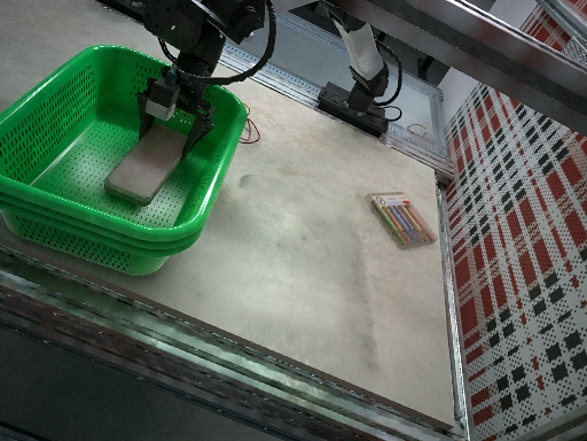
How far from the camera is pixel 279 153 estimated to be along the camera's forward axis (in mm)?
904

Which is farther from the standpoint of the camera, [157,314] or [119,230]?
[157,314]

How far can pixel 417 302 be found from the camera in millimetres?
754

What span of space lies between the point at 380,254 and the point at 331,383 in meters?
0.283

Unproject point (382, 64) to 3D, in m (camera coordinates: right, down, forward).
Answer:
(0.204, -0.356, 0.989)

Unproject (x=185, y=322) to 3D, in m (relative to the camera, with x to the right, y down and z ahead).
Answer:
(-0.145, 0.136, 0.577)

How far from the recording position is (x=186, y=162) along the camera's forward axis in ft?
2.365

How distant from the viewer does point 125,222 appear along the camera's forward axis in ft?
1.532

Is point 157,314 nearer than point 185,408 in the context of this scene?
Yes

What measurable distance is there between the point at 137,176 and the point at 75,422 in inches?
25.88

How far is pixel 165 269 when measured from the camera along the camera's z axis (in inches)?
23.67

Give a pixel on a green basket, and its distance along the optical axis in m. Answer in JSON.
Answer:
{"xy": [141, 267], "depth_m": 0.545}

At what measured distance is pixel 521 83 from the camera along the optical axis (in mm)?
260

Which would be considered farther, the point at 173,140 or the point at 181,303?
the point at 173,140

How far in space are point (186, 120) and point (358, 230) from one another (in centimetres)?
37.7

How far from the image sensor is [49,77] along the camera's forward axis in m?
0.582

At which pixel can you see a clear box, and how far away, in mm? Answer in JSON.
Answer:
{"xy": [405, 237], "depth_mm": 840}

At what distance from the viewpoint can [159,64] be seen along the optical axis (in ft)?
2.360

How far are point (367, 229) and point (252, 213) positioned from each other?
0.237 metres
